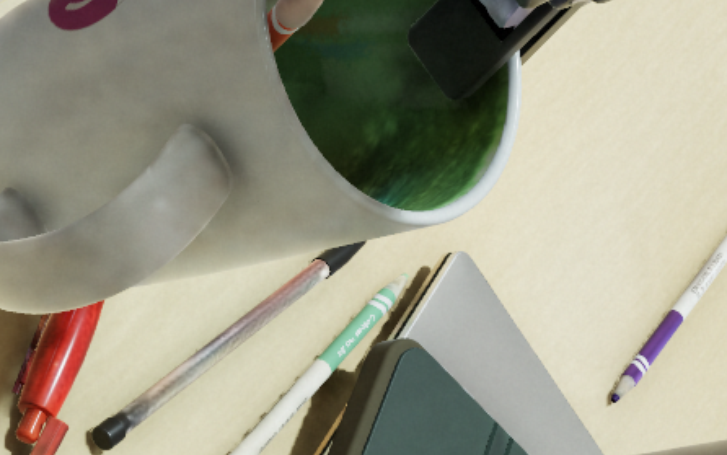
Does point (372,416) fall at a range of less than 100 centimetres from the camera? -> Yep.
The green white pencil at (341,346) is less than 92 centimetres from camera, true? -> Yep.
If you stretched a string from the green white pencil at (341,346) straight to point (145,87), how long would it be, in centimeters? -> 22.8 centimetres.
